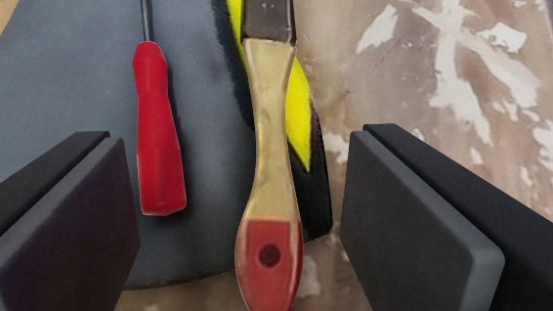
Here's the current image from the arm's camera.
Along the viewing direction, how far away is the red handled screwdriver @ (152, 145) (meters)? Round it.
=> 0.11 m.
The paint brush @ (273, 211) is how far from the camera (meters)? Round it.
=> 0.11 m.
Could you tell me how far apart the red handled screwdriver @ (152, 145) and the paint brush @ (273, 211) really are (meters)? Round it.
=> 0.05 m.
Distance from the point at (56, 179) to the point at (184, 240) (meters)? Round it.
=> 0.09 m.
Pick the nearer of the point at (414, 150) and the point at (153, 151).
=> The point at (414, 150).
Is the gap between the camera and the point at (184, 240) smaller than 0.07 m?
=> No.
